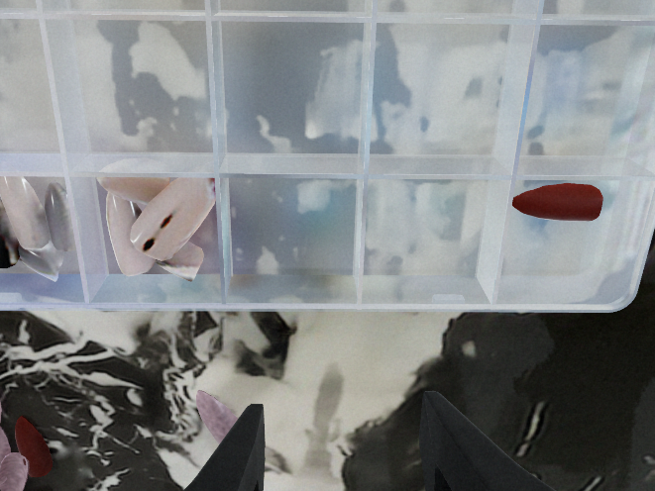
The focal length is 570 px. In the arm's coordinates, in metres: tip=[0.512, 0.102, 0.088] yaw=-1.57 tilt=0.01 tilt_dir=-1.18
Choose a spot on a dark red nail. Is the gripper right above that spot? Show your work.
Dark red nail: pixel (582, 208)
Where the gripper would land: (333, 314)
Offset right in the picture ≈ 0.060 m
Offset up in the picture ≈ 0.034 m
Picture right, in the arm's axes = (cos(yaw), sin(yaw)) = (cos(-1.57), sin(-1.57)) = (0.001, -1.000)
Picture up, in the arm's axes = (-sin(yaw), cos(yaw)) = (1.000, 0.001)
Move = offset right * picture right + offset up * picture up = 0.060 * (0.001, -1.000) + 0.034 * (1.000, 0.001) = (0.034, -0.060) m
Goal = tip + move = (0.512, 0.102) + (0.034, -0.060) = (0.546, 0.042) m
Distance to move = sqrt(0.034^2 + (-0.060)^2) = 0.069 m
Lined up (within 0.02 m)? 0.069 >= 0.02, so no
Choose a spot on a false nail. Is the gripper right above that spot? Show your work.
False nail: pixel (32, 218)
Where the gripper would land: (333, 314)
Offset right in the picture ≈ -0.075 m
Offset up in the picture ≈ 0.032 m
Picture right, in the arm's axes = (cos(yaw), sin(yaw)) = (cos(-1.57), sin(-1.57)) = (0.001, -1.000)
Picture up, in the arm's axes = (-sin(yaw), cos(yaw)) = (1.000, 0.001)
Move = offset right * picture right + offset up * picture up = -0.075 * (0.001, -1.000) + 0.032 * (1.000, 0.001) = (0.032, 0.075) m
Goal = tip + move = (0.512, 0.102) + (0.032, 0.075) = (0.544, 0.177) m
Distance to move = sqrt(0.032^2 + 0.075^2) = 0.082 m
Lined up (within 0.02 m)? 0.082 >= 0.02, so no
